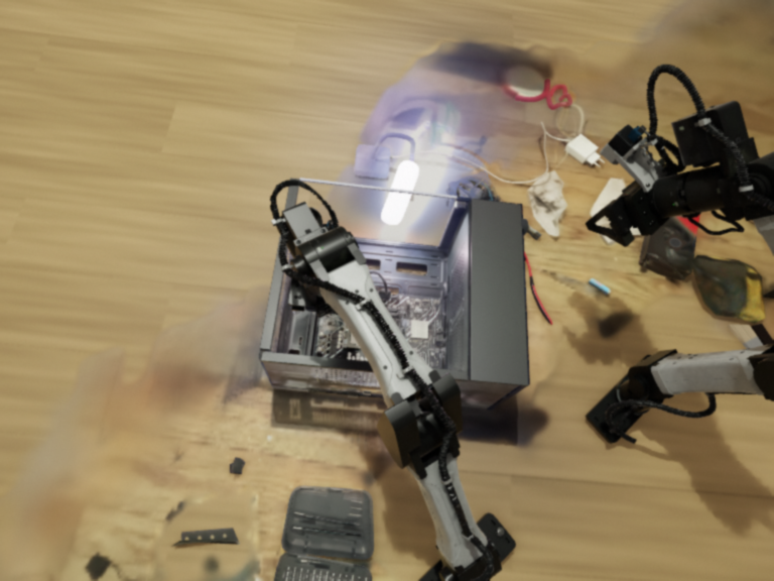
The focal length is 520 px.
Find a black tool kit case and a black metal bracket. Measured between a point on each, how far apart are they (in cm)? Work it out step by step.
Black tool kit case: at (295, 559), depth ≈ 84.5 cm
Black metal bracket: at (220, 536), depth ≈ 86.0 cm
Difference across the image ≈ 13.2 cm
Depth difference = 86.0 - 84.5 = 1.5 cm
Straight-line distance = sqrt(difference across the image^2 + depth difference^2) = sqrt(13.2^2 + 1.5^2) = 13.3 cm
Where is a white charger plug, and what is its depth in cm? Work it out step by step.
Position in the image: (584, 152)
Opposite edges: (570, 141), (597, 161)
Apparent span = sqrt((597 - 570)^2 + (161 - 141)^2) = 34 px
Real span ≈ 7.9 cm
Distance from the camera = focal length * real span / apparent span = 520 * 7.9 / 34 = 120.8 cm
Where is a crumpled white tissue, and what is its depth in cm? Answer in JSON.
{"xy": [552, 202], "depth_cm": 118.8}
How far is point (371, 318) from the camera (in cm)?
61.9
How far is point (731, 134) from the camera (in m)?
0.61
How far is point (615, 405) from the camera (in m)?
0.89
